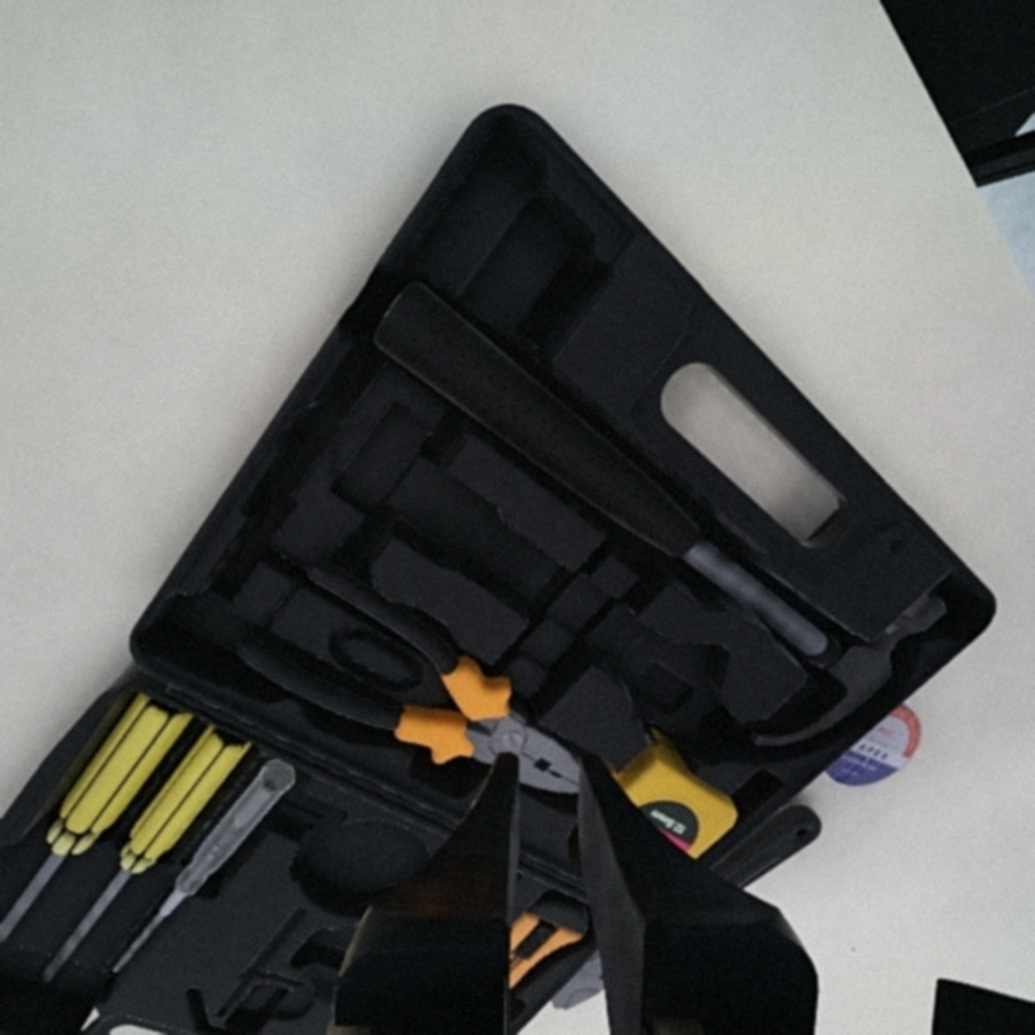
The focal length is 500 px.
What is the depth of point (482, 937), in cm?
6.8
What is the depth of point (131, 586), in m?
0.196
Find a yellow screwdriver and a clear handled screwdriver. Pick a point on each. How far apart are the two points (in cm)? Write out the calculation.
Yellow screwdriver: at (141, 725), depth ≈ 19.1 cm
Clear handled screwdriver: at (259, 801), depth ≈ 20.8 cm
Difference in the image plane ≈ 5.3 cm
Depth difference = 20.8 − 19.1 = 1.7 cm
Distance = √(difference in the image plane² + depth difference²) = √(5.3² + 1.7²) = 5.6 cm
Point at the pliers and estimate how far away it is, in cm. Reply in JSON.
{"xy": [490, 720], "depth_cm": 20.6}
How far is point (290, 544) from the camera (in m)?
0.182
